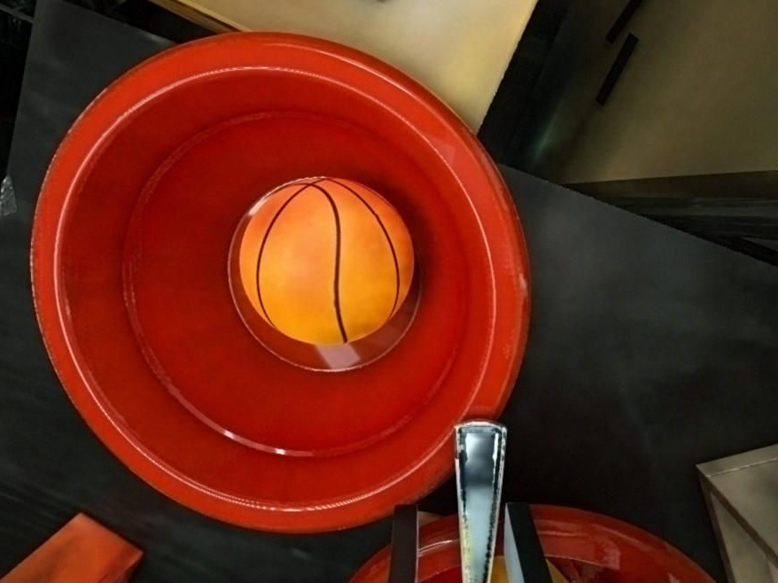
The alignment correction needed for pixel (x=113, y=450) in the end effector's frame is 0.126 metres to the left and 0.013 metres up.
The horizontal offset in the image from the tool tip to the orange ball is 0.040 metres to the left.
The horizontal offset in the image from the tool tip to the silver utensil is 0.006 metres to the right.
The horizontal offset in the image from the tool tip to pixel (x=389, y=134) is 0.024 metres to the left.
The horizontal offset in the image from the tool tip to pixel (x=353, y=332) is 0.036 metres to the left.
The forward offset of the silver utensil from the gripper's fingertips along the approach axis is 0.008 metres.
